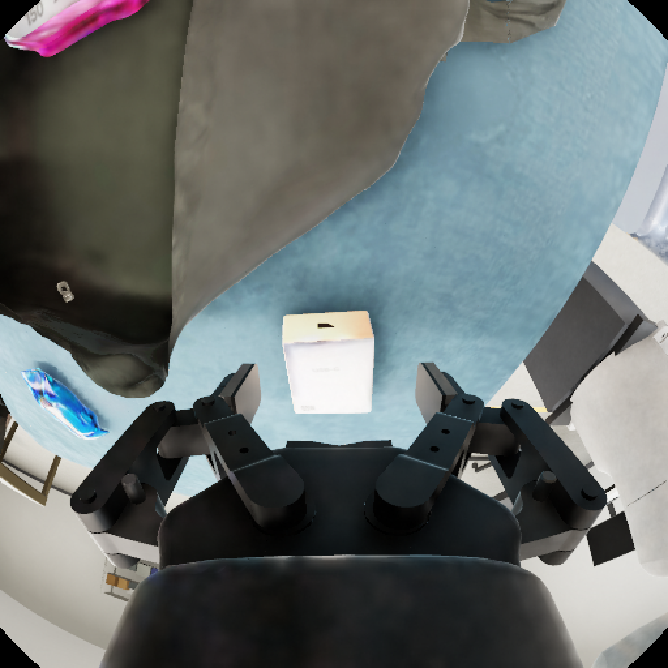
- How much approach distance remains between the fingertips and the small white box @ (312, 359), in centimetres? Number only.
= 2.9
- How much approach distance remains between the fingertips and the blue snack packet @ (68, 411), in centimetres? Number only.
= 6.4
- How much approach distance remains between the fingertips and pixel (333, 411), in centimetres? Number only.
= 5.3
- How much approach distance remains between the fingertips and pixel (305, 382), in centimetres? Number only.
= 3.8
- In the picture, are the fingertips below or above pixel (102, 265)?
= below
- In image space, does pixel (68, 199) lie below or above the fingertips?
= above
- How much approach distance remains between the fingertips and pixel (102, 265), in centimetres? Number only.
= 1.9
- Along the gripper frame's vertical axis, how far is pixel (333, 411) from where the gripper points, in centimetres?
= down 5.2
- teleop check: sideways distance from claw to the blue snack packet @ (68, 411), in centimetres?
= left 29.4
